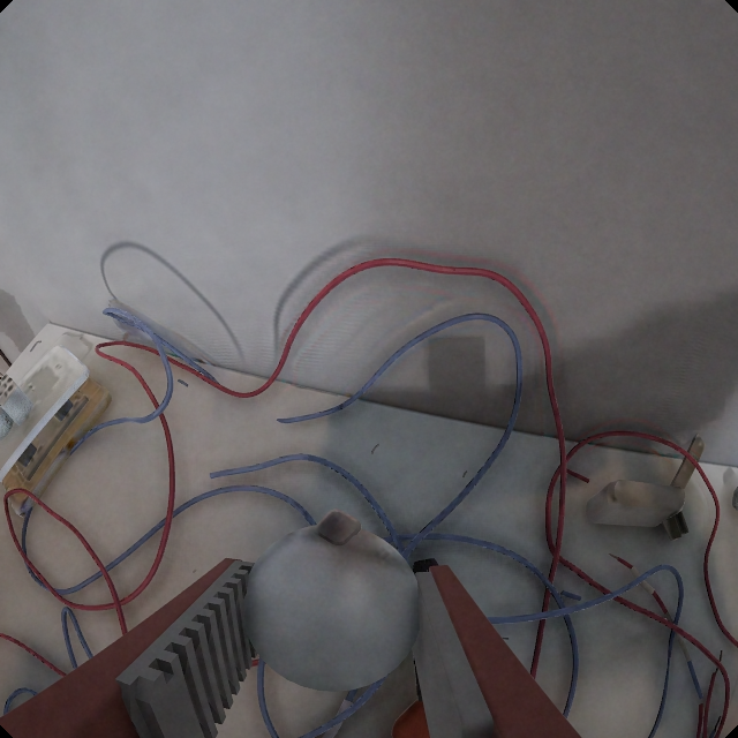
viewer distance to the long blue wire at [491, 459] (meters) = 0.154
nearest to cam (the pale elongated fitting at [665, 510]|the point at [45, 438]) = pale elongated fitting at [665, 510]
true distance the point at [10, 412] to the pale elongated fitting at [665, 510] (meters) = 0.394
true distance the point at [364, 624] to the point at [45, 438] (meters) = 0.254
